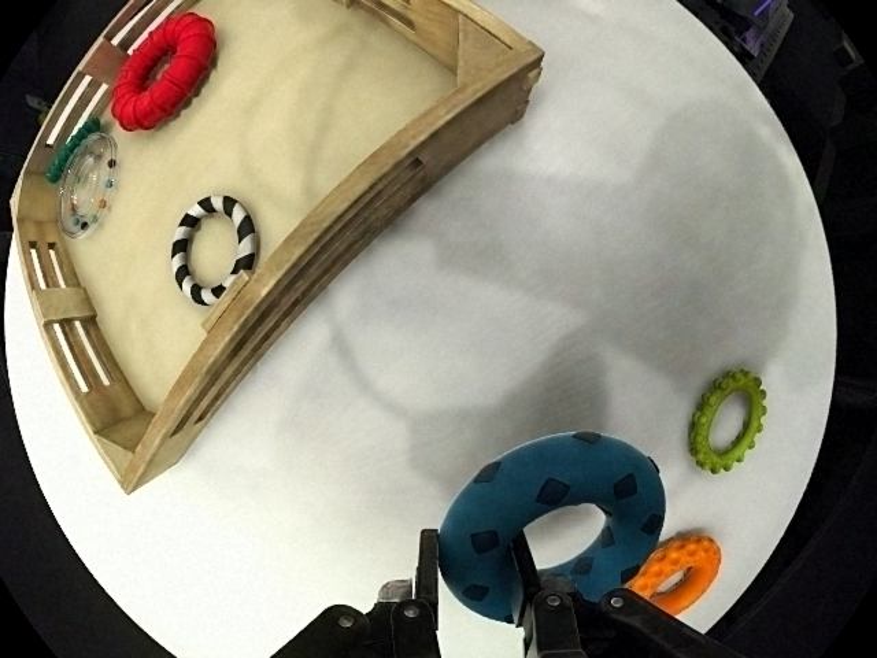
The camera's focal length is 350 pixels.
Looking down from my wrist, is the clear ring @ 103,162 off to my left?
Yep
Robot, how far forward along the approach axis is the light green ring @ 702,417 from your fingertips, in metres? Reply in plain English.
Ignoring sideways offset, the light green ring @ 702,417 is ahead of the fingertips along the gripper's pointing direction by 0.036 m.
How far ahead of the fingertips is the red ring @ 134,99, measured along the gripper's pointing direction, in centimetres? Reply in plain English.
Along where the gripper points, the separation between its tips and the red ring @ 134,99 is 3.8 cm.
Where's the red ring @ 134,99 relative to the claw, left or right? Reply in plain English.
From the hand's current position, the red ring @ 134,99 is to the left.
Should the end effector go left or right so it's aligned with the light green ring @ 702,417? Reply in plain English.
From the hand's current position, the light green ring @ 702,417 is to the right.
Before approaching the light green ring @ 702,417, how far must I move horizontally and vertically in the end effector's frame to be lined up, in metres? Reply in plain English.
The alignment correction needed for the light green ring @ 702,417 in the gripper frame is 0.136 m to the right and 0.030 m up.
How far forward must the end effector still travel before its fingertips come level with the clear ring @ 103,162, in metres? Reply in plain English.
The approach-axis offset between the TCP and the clear ring @ 103,162 is 0.047 m.
